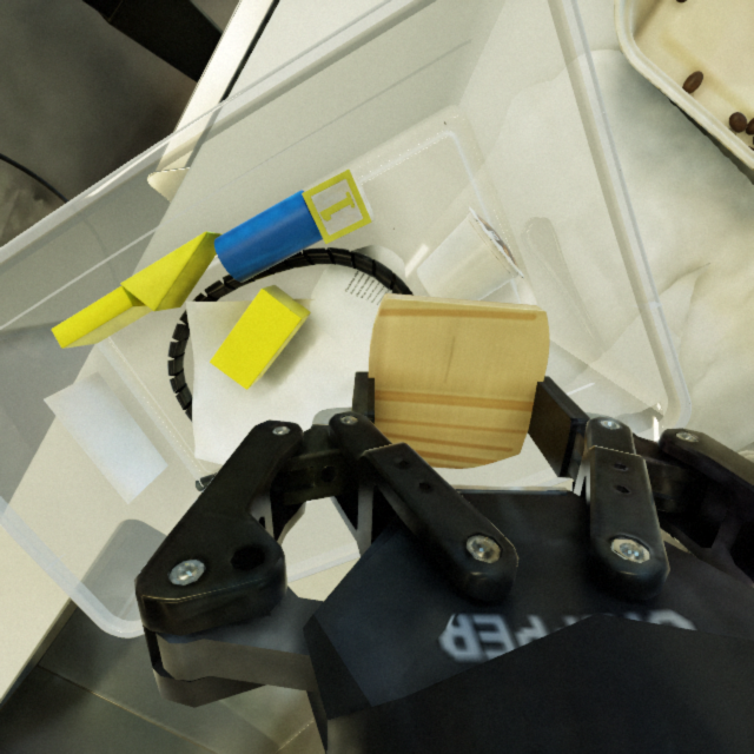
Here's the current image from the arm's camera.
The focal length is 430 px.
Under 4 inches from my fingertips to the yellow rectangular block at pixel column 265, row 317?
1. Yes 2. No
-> 2
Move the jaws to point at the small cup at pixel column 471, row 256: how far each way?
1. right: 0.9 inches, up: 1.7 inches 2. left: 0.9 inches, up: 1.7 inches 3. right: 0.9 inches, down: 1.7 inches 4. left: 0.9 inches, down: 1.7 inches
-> 1
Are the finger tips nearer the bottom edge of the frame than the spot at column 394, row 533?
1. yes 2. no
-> 2
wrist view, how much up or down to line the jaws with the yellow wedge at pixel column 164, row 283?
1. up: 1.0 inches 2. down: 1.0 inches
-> 1
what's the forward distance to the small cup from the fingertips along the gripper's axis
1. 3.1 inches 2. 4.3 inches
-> 1
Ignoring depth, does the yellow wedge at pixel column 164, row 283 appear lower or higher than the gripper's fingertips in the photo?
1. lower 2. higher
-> 2
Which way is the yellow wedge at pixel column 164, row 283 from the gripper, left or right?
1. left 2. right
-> 1
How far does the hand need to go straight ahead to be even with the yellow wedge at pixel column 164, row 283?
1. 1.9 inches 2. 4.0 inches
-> 2
